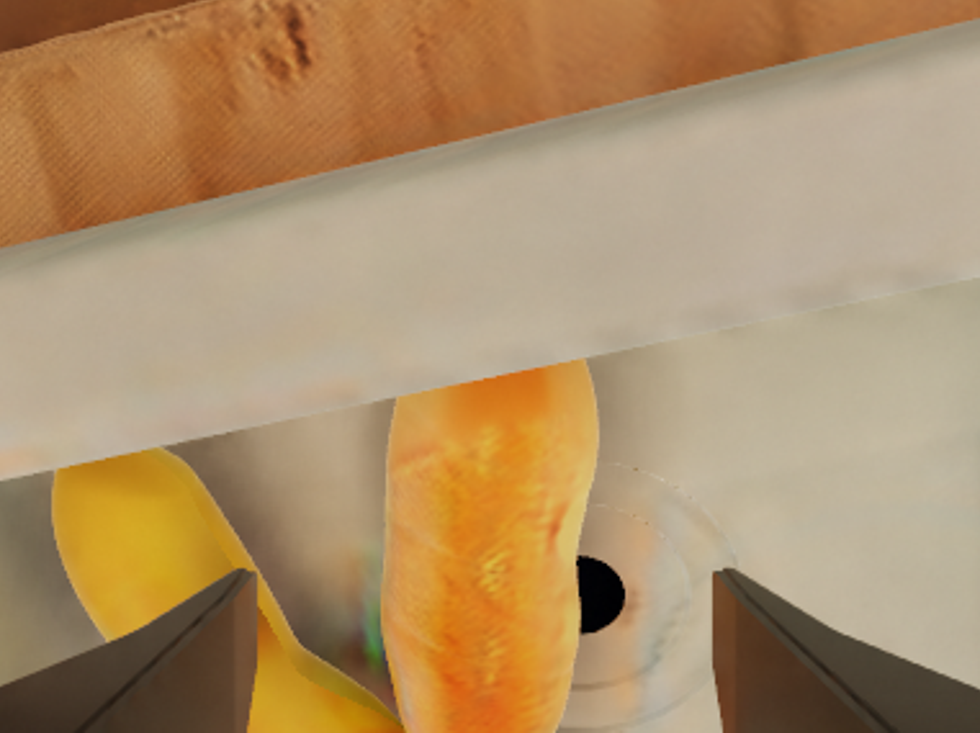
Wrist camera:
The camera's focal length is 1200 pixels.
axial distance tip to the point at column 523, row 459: 3.9 cm
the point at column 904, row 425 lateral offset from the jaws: right: 7.4 cm
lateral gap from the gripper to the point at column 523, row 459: right: 0.6 cm
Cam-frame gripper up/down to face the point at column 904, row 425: up
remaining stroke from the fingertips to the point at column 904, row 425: 6.5 cm
